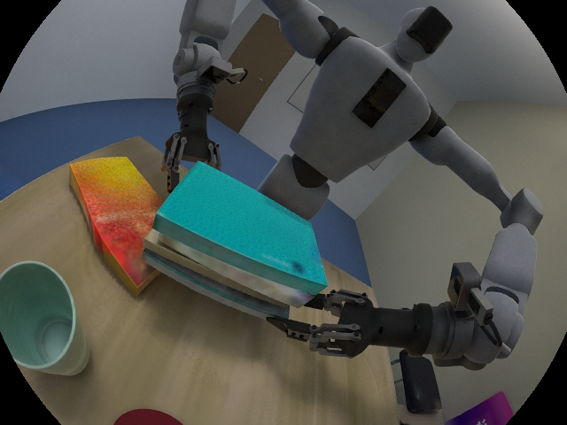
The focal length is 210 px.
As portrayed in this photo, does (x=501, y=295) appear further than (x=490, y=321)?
Yes

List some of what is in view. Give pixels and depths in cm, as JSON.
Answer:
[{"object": "turquoise book", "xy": [200, 224], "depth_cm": 18.0}, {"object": "grey book", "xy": [215, 292], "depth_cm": 22.1}, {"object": "black stool", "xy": [416, 394], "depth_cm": 61.2}, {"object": "light green cup", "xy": [65, 311], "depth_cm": 10.9}]

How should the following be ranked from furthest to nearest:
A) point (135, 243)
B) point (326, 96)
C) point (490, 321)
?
point (326, 96) → point (135, 243) → point (490, 321)

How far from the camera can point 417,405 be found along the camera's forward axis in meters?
0.56

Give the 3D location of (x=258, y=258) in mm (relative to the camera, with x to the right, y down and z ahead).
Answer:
(-23, 43, 193)

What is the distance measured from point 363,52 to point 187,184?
440mm

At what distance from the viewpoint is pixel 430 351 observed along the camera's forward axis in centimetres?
16.3

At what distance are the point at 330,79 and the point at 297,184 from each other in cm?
27.8

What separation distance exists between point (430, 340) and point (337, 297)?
0.14 meters

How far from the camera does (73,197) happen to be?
0.721 ft

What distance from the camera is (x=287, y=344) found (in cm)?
29.4

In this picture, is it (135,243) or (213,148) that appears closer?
(135,243)

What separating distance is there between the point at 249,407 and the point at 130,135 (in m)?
2.18

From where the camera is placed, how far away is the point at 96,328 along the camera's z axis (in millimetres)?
145

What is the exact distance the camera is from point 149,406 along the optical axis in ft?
0.40

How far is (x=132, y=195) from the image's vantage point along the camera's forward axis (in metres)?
0.29

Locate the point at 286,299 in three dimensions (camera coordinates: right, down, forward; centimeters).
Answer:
(0.4, 10.1, 23.2)

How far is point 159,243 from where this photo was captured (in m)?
0.20
